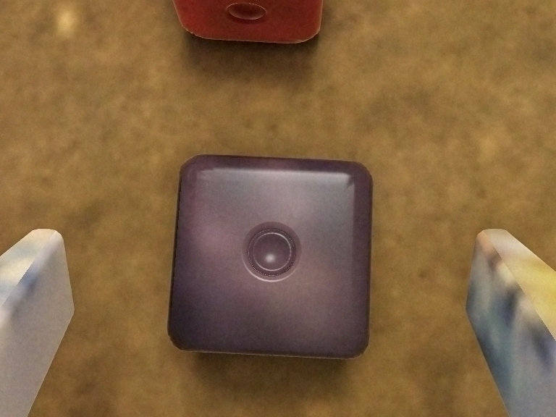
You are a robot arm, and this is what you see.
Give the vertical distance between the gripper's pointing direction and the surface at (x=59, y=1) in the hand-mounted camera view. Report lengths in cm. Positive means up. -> +3.3
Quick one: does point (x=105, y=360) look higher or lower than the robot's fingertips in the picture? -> lower
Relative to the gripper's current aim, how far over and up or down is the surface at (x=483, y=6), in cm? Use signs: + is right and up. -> [+5.2, +3.2]
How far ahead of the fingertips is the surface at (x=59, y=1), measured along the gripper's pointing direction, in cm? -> 7.3
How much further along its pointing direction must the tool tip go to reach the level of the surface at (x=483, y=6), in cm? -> 7.1
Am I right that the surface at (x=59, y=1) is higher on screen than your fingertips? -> yes
